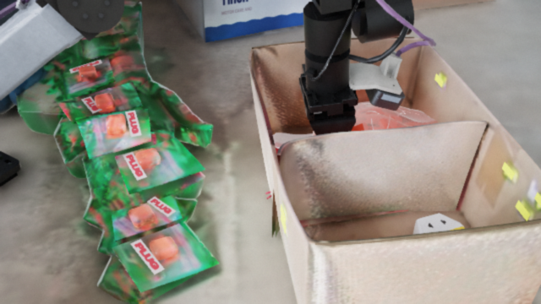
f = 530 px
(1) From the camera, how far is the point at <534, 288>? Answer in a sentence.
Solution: By my estimate, the point at <534, 288> is 551 millimeters from the camera.
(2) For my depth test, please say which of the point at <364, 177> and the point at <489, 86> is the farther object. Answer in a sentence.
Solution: Of the point at <364, 177> and the point at <489, 86>, the camera is farther from the point at <489, 86>.
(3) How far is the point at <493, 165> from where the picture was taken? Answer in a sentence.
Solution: The point at <493, 165> is at a depth of 609 millimeters.
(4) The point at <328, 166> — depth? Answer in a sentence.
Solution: By my estimate, the point at <328, 166> is 621 millimeters from the camera.
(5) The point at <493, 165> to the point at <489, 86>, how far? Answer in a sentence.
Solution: Taking depth into account, the point at <493, 165> and the point at <489, 86> are 404 millimeters apart.
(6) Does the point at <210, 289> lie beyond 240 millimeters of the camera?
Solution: yep
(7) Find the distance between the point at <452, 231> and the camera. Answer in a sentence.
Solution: The camera is separated from the point at <452, 231> by 463 millimeters.
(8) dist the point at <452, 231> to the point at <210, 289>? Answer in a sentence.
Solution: In the real scene, the point at <452, 231> and the point at <210, 289> are separated by 273 millimeters, point to point.
